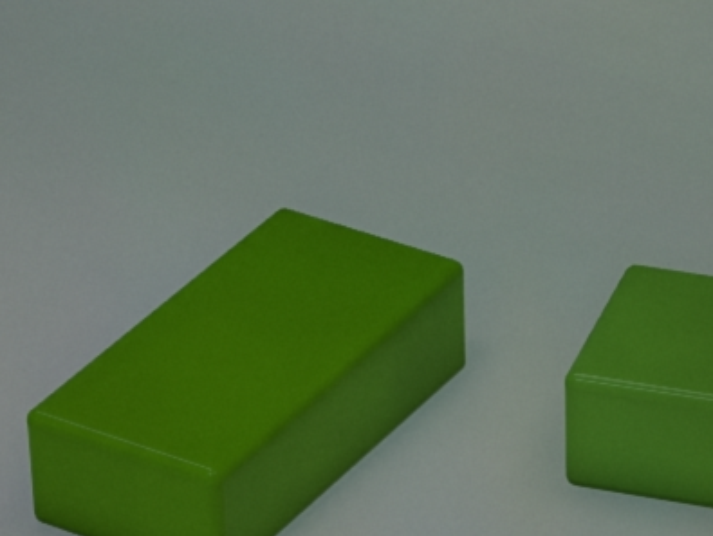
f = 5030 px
Prompt: How far is the long green block seen at [295, 347] from me, looking through this camera?
Response: About 0.627 metres from the camera.

Prompt: depth of the spot at [394, 246]
Response: It's roughly 0.647 metres from the lens.

Prompt: Is it more than 0.3 metres from the camera to the spot at [89, 406]?
Response: Yes.

Prompt: What's the depth to the spot at [333, 329]?
Response: Estimated at 0.630 metres.

Prompt: camera to the spot at [298, 426] distance pls
Response: That's 0.617 metres.

Prompt: please estimate depth for the spot at [100, 399]
Response: About 0.618 metres.

Prompt: What's the distance to the spot at [69, 470] from the camera position?
Response: 0.617 metres, roughly.

Prompt: Would the spot at [280, 435] be more than 1 metre from the camera in this shot?
Response: No.

